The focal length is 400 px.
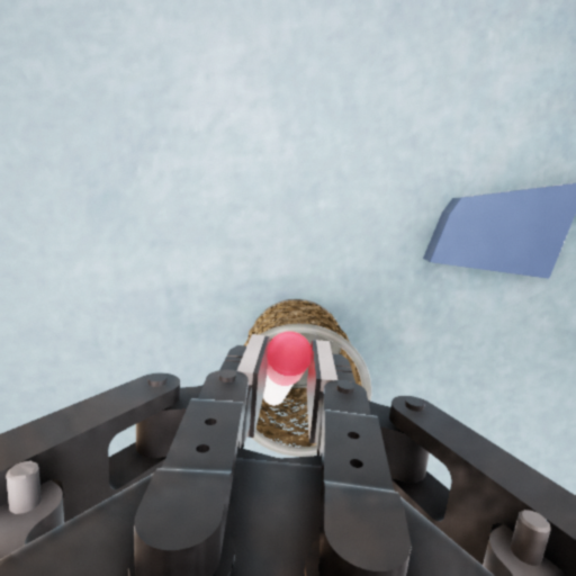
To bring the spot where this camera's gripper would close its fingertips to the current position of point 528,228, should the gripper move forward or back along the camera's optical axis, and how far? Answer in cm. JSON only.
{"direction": "forward", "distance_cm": 14.7}

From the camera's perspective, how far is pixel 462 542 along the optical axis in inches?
3.42

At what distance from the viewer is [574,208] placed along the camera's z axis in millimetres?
295

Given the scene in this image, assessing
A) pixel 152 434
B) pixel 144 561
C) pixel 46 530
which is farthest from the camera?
pixel 152 434

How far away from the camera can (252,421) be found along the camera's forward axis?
0.124m

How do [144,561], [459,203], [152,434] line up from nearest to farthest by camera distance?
[144,561], [152,434], [459,203]

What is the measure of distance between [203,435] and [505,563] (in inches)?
2.32

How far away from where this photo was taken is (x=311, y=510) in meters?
0.070

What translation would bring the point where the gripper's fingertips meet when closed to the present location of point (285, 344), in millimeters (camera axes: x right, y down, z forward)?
(-1, -9, 1)

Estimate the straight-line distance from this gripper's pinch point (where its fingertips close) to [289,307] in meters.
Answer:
0.149

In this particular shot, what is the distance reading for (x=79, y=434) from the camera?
3.28 inches

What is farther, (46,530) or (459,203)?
(459,203)

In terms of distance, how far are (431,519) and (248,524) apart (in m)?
0.053

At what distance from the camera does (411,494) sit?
0.102 metres

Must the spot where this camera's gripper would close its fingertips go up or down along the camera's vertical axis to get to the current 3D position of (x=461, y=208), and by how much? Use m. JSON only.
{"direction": "up", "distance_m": 0.090}

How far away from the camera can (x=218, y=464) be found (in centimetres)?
7.0

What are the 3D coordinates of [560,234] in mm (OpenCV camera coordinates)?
(205, -40, 299)

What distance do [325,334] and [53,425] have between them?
17.2cm

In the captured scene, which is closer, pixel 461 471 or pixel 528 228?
pixel 461 471

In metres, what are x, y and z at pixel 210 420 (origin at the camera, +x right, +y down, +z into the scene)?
(-0.016, 0.028, 0.084)

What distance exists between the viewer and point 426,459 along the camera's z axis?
10.6 centimetres

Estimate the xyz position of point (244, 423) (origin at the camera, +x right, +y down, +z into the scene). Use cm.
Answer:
(-1.2, 3.9, 11.4)

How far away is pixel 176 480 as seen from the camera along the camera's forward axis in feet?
0.204

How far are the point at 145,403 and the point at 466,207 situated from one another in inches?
10.89

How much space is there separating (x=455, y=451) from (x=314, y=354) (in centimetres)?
5.9

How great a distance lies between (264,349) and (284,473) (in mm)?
63

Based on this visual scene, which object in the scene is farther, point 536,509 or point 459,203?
point 459,203
